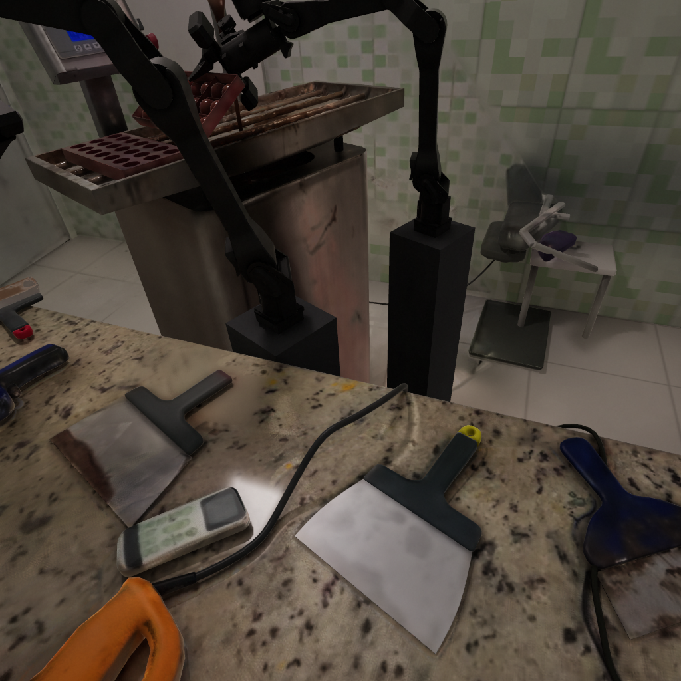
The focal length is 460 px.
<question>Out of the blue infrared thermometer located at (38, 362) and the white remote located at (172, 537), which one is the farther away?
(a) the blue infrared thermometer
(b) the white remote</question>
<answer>a</answer>
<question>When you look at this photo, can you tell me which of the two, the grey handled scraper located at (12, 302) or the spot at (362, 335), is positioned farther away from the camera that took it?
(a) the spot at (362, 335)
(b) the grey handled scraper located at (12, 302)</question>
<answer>a</answer>
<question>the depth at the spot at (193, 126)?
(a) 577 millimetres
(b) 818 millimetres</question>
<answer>a</answer>
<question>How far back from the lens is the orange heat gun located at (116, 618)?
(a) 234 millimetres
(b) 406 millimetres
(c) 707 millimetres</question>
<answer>b</answer>
